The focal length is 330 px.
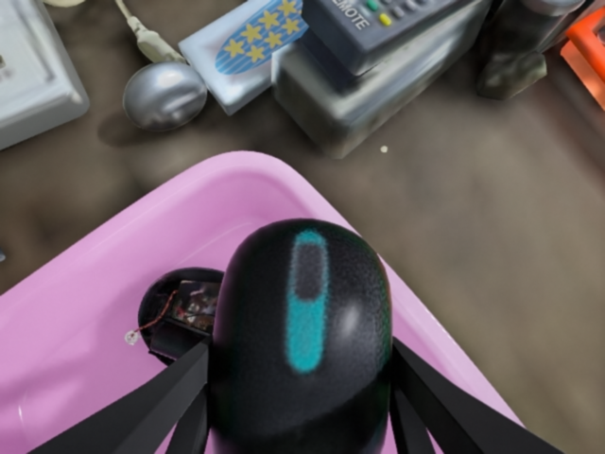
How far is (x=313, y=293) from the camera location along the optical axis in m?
0.086

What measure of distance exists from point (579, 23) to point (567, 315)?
176 mm

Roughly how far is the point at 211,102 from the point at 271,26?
5.9 centimetres

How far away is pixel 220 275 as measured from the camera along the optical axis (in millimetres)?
183

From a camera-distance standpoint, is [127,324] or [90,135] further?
[90,135]

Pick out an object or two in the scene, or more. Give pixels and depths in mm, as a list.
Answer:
- black computer mouse (277, 322): 84 mm
- dark grey cylinder (535, 23): 168 mm
- cream power cord (151, 45): 210 mm

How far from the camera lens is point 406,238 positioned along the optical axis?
0.650 feet

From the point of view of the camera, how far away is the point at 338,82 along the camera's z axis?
166 millimetres

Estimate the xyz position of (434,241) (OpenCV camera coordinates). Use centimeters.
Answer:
(7.9, 0.9, 19.8)

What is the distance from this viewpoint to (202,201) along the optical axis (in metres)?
0.174

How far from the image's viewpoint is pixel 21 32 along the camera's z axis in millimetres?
193

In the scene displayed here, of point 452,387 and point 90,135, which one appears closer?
point 452,387

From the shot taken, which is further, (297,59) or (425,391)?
(297,59)

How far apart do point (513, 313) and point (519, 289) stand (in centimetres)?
1.4

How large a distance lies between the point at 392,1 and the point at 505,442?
0.163 meters

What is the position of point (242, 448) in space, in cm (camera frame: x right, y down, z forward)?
(-1.6, 5.8, 8.6)

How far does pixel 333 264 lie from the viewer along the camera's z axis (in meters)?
0.091

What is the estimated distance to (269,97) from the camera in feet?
0.709
